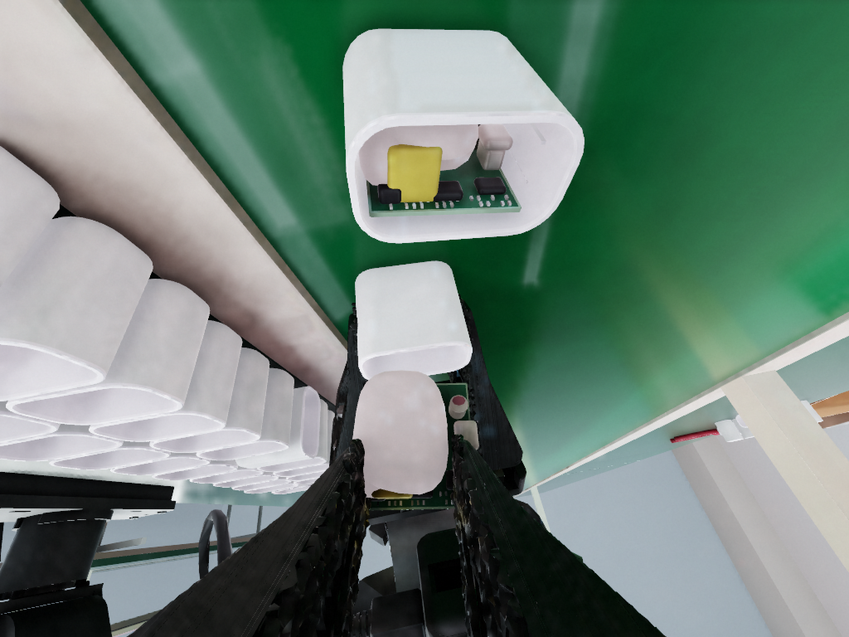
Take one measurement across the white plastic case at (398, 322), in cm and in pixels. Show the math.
True size ≈ 4.2 cm
Endpoints: (358, 327), (463, 314)
Apparent size = √((463 - 358)² + (327 - 314)²) = 106 px
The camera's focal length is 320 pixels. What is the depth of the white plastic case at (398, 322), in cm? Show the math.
Depth = focal length × true size / apparent size = 320 × 4.2 / 106 = 12.7 cm
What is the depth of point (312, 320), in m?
0.154
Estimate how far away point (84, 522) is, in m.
0.316
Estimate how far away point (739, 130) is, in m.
0.110
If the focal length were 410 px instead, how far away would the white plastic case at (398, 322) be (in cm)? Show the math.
Depth = focal length × true size / apparent size = 410 × 4.2 / 106 = 16.2 cm
